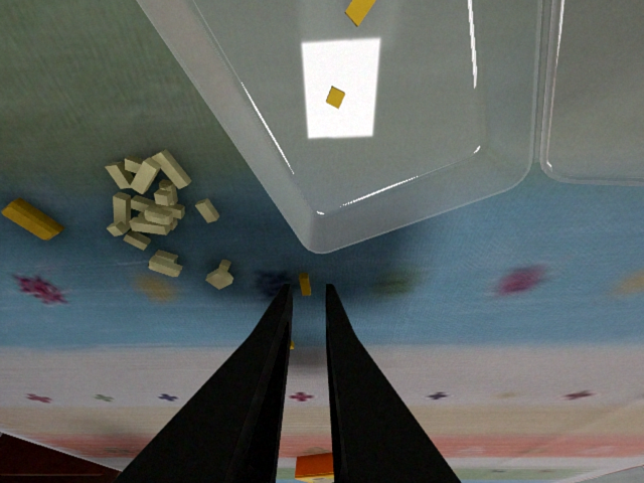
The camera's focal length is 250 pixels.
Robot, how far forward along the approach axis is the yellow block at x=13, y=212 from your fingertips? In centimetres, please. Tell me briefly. Around 0.7 centimetres to go.
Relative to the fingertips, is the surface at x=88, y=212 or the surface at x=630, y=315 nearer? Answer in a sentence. Closer one's the surface at x=88, y=212.
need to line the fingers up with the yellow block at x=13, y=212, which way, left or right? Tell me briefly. Should be left.
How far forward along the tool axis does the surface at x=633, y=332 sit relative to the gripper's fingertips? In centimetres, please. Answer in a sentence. It's 0.9 centimetres.
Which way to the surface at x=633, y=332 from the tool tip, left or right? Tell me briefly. Right!
